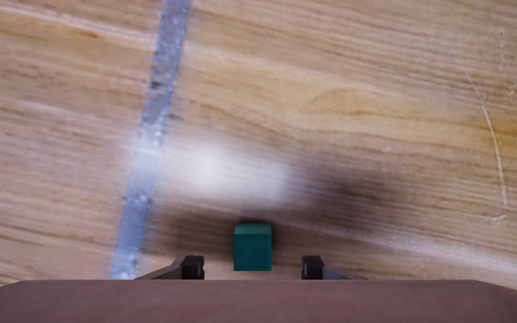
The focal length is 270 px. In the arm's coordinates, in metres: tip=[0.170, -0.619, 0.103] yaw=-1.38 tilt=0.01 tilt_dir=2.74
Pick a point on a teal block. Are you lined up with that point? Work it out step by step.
Teal block: at (248, 247)
Spot straight below the gripper: (253, 254)
Offset right in the image ≈ -0.003 m
Offset up in the image ≈ 0.005 m
Image right, in the arm's axes = (cos(yaw), sin(yaw)) = (cos(-1.38), sin(-1.38)) = (0.190, -0.982)
Image up, in the arm's axes = (-sin(yaw), cos(yaw)) = (0.982, 0.190)
Move = offset right * image right + offset up * image up = -0.003 * (0.190, -0.982) + 0.005 * (0.982, 0.190) = (0.004, 0.004) m
Goal = tip + move = (0.170, -0.619) + (0.004, 0.004) = (0.174, -0.615) m
Distance to move = sqrt(0.004^2 + 0.004^2) = 0.006 m
Lined up (within 0.02 m)? 0.006 < 0.02, so yes
